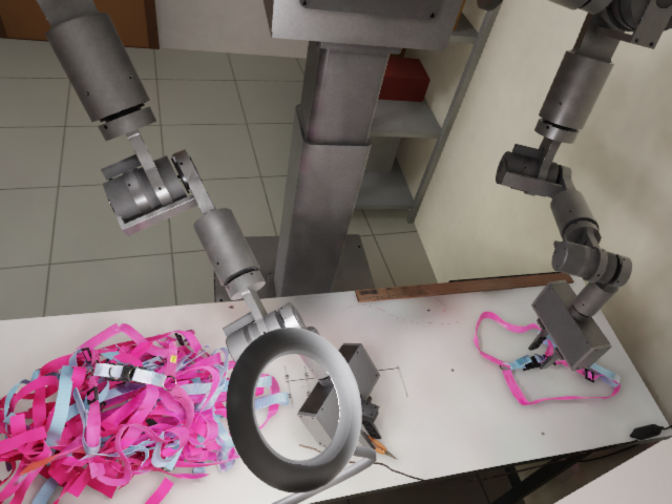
The point at (168, 485) and the wooden ruler @ (537, 281) are 0.99 meters apart.
Comparing how far the point at (442, 274) and the wooden ruler @ (537, 281) are from the camera, the farther is the point at (442, 274).
Along the camera's viewing axis, the point at (322, 38) is 0.85 meters out.
The camera is separated from the black inline cord switch @ (641, 432) by 1.05 meters.
The estimated depth of the point at (311, 426) from the camera is 0.81 meters.
The distance from the camera to the point at (465, 231) is 2.00 meters.
